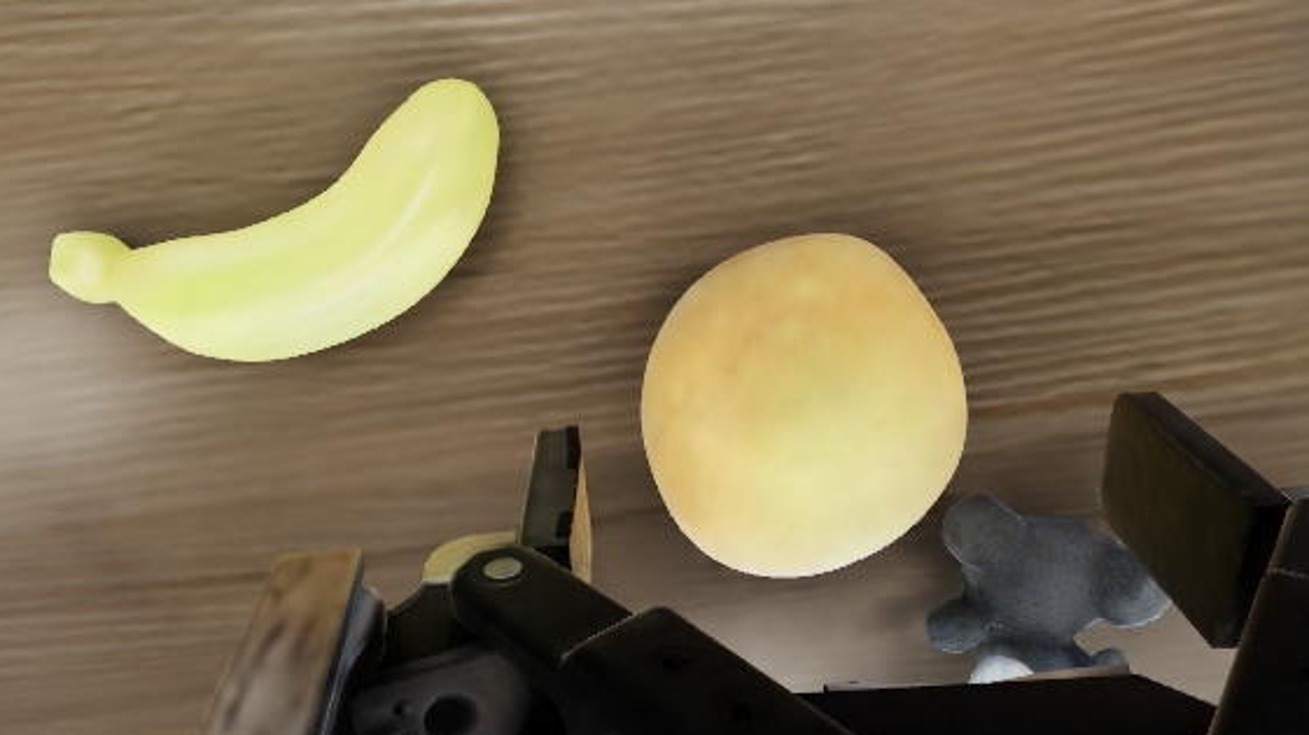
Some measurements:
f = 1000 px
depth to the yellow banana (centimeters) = 19
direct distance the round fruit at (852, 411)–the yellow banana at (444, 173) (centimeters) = 9
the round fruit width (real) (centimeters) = 6
